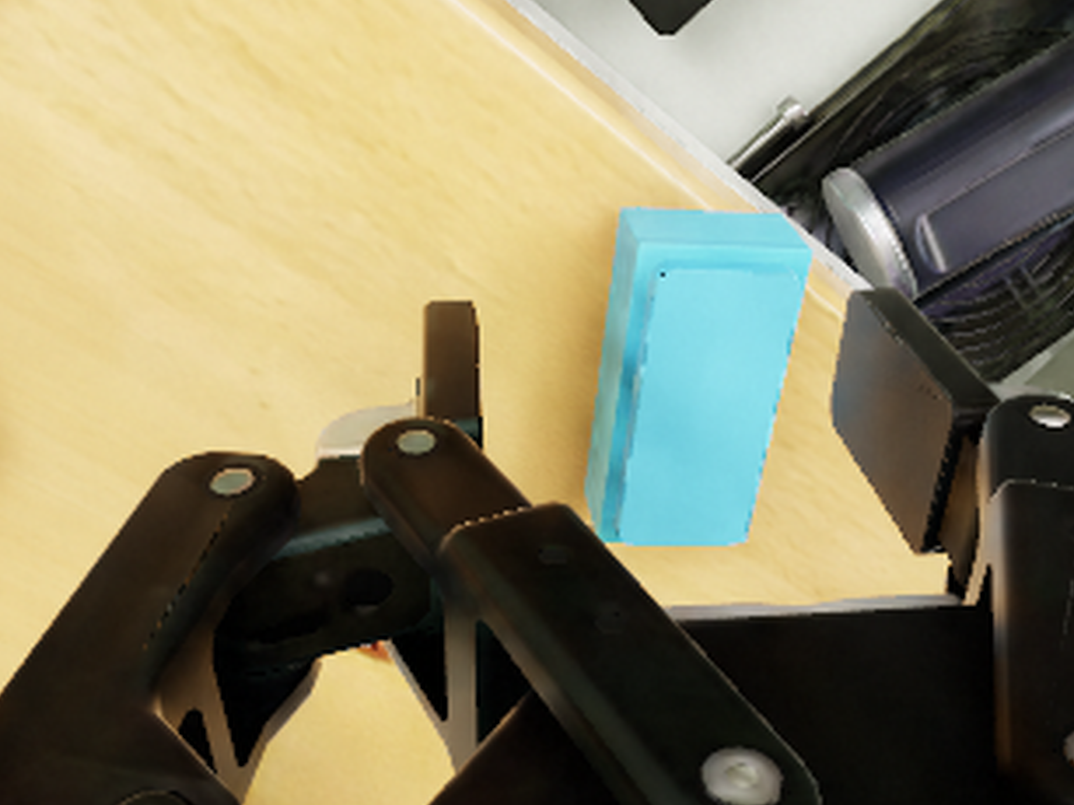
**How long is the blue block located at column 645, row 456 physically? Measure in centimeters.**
roughly 6.5 centimeters

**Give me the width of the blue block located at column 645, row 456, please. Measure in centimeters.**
roughly 3.5 centimeters

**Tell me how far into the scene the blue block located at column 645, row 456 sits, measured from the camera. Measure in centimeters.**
roughly 21.5 centimeters

